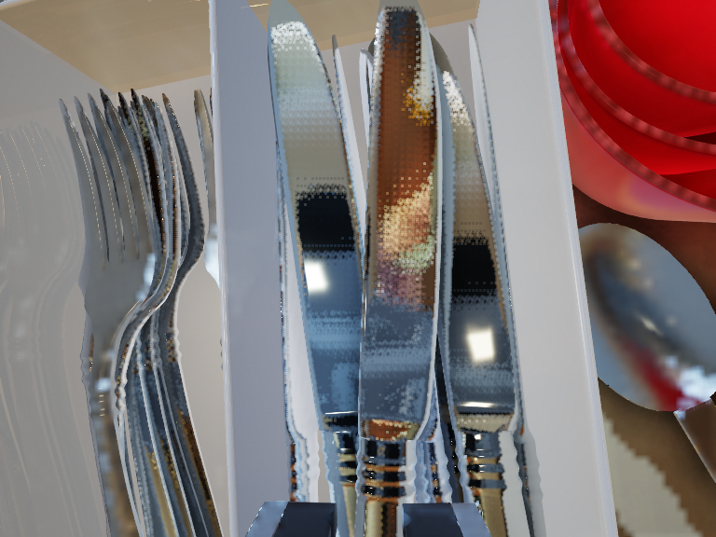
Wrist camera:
### In the actual world, the dinner fork @ (180,405) is how far from the table knife @ (397,282)?
A) 6.4 in
B) 12.9 in
C) 1.6 in
D) 3.2 in
D

### I need the actual distance from the point at (112,176) to the point at (642,81), not the on-screen one.
A) 1.6 in
B) 0.9 in
C) 3.0 in
D) 5.6 in
D

### Estimate, in the real 3D scene, the distance from the point at (307,339) to the point at (338,75).
A) 6.4 in
B) 1.5 in
C) 3.1 in
D) 0.7 in
C

### Length of the straight line joining the point at (701,0) and the point at (273,66)?
A) 2.6 in
B) 14.4 in
C) 4.6 in
D) 8.1 in
C

### Which has the lower depth value, the dinner fork @ (180,405) or the table knife @ (397,282)?
A) the table knife
B) the dinner fork
A

